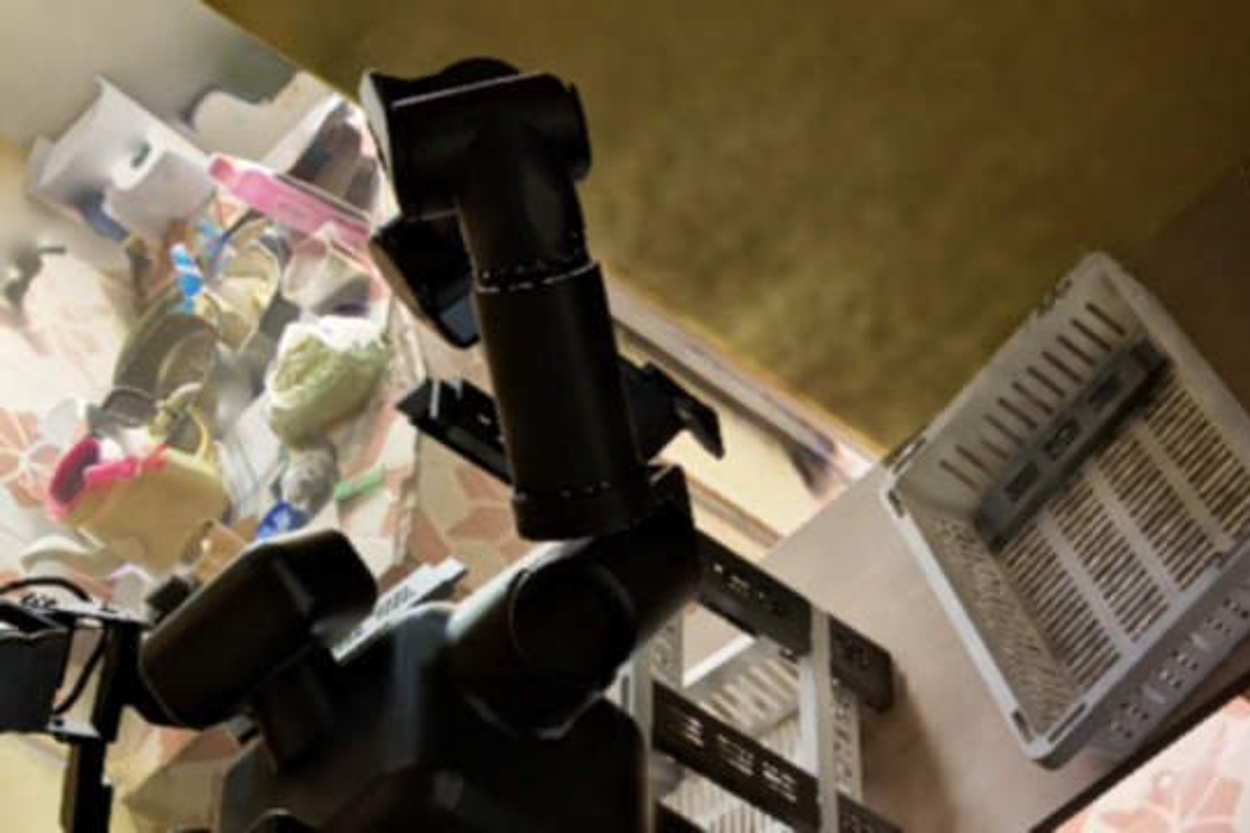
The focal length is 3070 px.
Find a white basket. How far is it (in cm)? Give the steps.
Location: (1248, 551)
Edge pixels: (965, 647), (1226, 386)
Span in the image = √((1226 - 965)² + (647 - 386)²) = 369 px
True span ≈ 29.1 cm
Depth = focal length · true span / span in the image = 3070 · 29.1 / 369 = 242.1 cm
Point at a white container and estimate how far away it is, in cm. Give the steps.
Location: (146, 207)
Edge pixels: (64, 135), (219, 249)
Span in the image = √((219 - 64)² + (249 - 135)²) = 192 px
True span ≈ 24.0 cm
Depth = focal length · true span / span in the image = 3070 · 24.0 / 192 = 383.8 cm
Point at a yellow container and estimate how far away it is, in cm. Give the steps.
Location: (135, 533)
Edge pixels: (114, 575), (127, 386)
Span in the image = √((127 - 114)² + (575 - 386)²) = 189 px
True span ≈ 21.0 cm
Depth = focal length · true span / span in the image = 3070 · 21.0 / 189 = 341.1 cm
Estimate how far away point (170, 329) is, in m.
3.538
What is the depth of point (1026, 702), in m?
2.375
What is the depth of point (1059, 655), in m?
2.480
